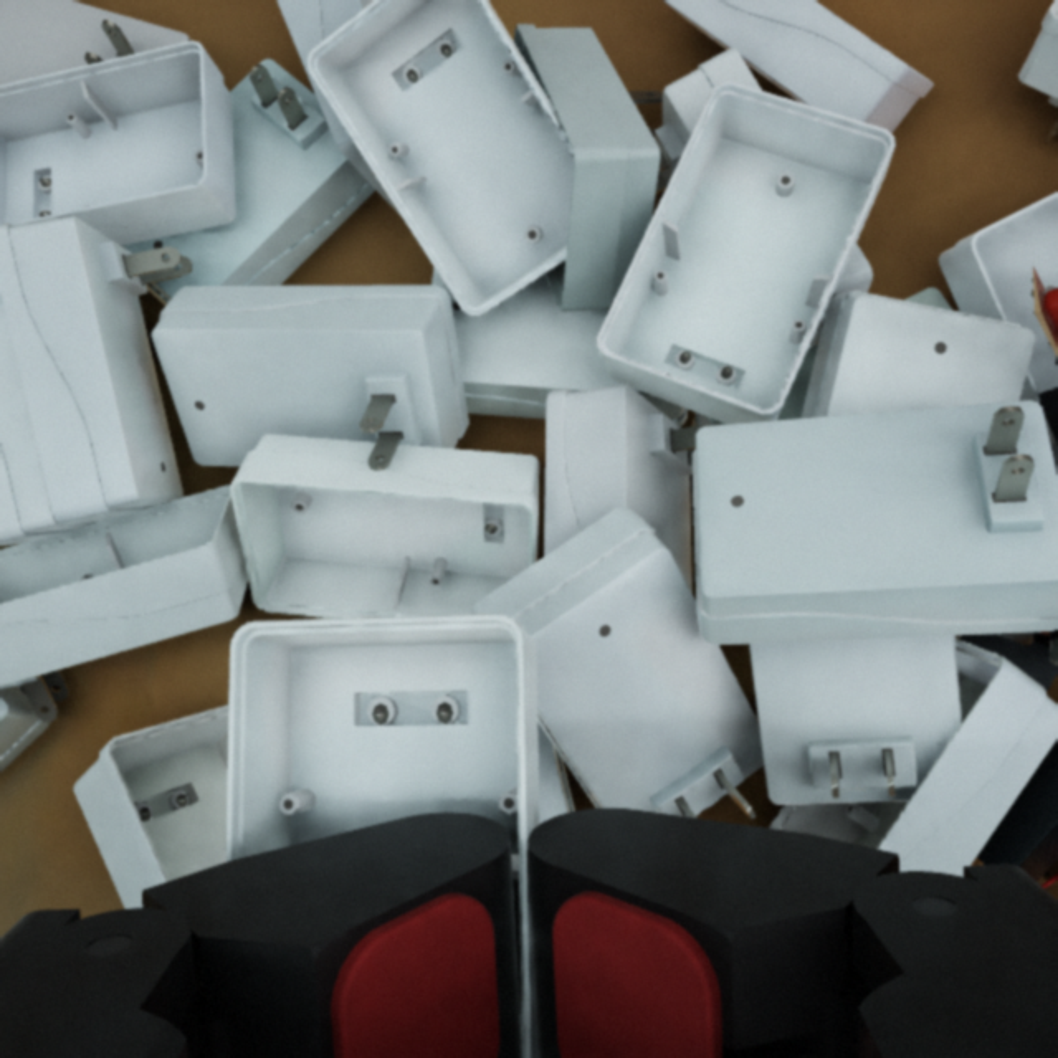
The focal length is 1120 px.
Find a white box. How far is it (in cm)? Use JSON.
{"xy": [972, 534], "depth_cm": 25.5}
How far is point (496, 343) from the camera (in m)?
0.349
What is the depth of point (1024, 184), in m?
0.380
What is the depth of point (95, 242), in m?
0.328
